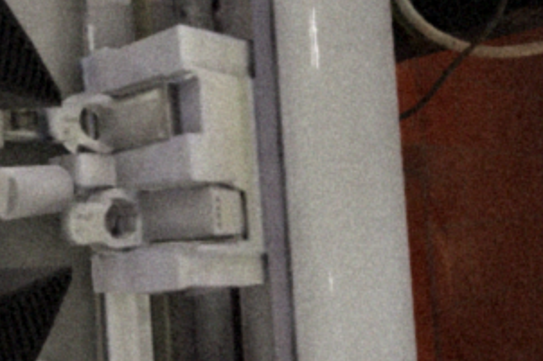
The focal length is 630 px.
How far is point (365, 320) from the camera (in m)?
0.244
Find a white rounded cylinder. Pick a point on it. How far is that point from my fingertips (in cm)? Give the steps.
Where the fingertips would meet: pixel (27, 188), depth ≈ 19.9 cm
White rounded cylinder: pixel (13, 200), depth ≈ 21.9 cm
Ahead = object depth − fingertip depth = 21.9 − 19.9 = 2.0 cm
Right of the fingertips ≈ -1.3 cm
Down from the fingertips ≈ 0.4 cm
Total distance = √(ahead² + right² + down²) = √(2.0² + (-1.3)² + 0.4²) = 2.4 cm
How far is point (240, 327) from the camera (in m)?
0.305
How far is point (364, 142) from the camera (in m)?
0.253
